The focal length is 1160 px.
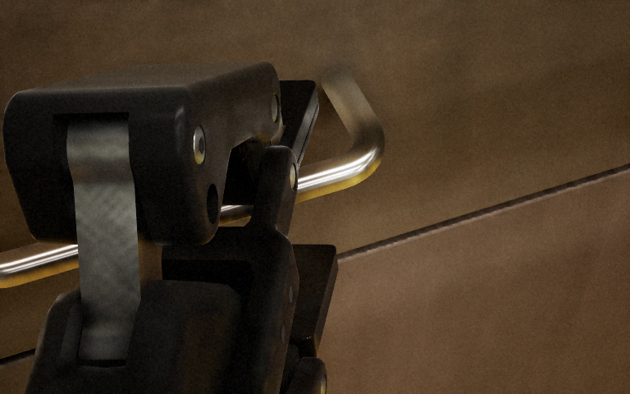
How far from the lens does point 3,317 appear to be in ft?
1.039

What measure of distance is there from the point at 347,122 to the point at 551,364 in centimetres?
22.3

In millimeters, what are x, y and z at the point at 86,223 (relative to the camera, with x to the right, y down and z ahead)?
(-32, 4, 163)

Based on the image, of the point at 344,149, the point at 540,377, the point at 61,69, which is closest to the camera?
the point at 61,69

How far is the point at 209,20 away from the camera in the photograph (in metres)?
0.268

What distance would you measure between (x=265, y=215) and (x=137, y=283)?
0.157 ft

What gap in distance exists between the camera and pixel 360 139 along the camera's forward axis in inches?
11.02

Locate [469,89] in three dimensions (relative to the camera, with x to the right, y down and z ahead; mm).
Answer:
(43, -30, 323)

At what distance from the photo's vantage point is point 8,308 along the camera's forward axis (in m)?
0.315

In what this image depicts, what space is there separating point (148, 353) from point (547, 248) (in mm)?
266

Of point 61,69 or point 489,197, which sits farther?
point 489,197

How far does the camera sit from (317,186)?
272mm

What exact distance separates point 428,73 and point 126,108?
16.4 cm

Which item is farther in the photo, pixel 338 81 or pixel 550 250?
pixel 550 250

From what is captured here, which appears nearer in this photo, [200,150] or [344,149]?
[200,150]

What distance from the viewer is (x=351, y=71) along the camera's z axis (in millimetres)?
299

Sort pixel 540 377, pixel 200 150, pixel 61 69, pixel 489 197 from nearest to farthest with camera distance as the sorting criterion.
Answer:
pixel 200 150 → pixel 61 69 → pixel 489 197 → pixel 540 377

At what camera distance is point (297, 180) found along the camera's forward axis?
22.5 centimetres

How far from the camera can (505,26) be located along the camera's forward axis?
30.9 cm

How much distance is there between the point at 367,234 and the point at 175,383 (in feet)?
0.655

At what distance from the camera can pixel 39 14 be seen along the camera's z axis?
248 millimetres

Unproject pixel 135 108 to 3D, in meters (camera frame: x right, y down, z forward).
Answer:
(-0.024, -0.012, 0.158)
